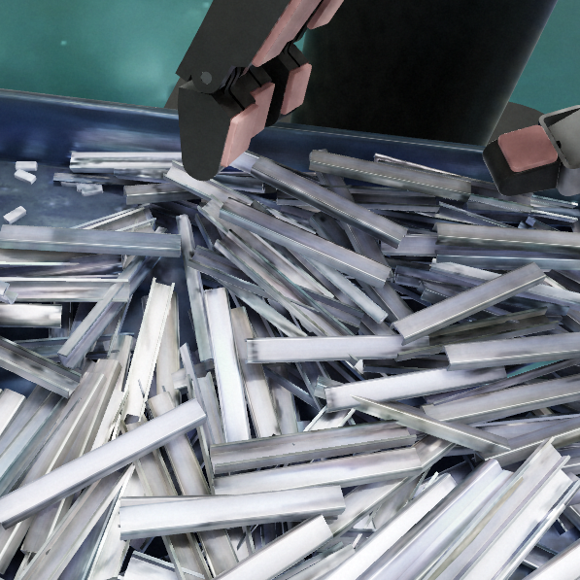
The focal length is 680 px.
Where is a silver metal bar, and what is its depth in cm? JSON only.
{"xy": [399, 174], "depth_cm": 32.8}
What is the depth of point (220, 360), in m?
0.28
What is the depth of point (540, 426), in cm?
28.5
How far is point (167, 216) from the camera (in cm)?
35.9
